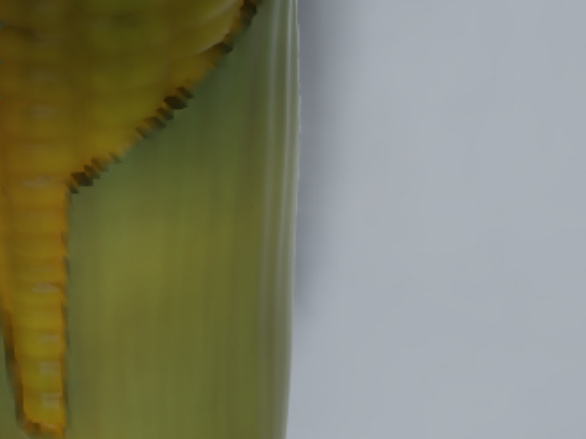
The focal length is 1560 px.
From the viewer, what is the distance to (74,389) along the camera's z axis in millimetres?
147

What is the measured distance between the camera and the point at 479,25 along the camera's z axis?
197 millimetres

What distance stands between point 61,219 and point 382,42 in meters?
0.07

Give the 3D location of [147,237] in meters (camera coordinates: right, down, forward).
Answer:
(-0.013, 0.002, 0.134)

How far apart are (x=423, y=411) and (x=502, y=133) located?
5.1cm

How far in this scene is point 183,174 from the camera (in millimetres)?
131

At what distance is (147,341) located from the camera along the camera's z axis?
145 millimetres

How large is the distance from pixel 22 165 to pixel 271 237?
30 millimetres

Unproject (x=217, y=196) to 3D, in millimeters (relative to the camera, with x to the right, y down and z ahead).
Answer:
(-7, -2, 136)

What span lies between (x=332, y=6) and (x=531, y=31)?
0.03m

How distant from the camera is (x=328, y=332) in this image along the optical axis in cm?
22.4

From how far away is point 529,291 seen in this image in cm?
22.9

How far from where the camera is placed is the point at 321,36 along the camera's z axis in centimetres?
19.2

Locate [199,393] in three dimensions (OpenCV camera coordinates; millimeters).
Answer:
(-9, 17, 153)

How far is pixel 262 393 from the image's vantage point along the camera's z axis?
0.529ft

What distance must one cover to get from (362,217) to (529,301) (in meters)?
0.03

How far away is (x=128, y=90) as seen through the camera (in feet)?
0.40
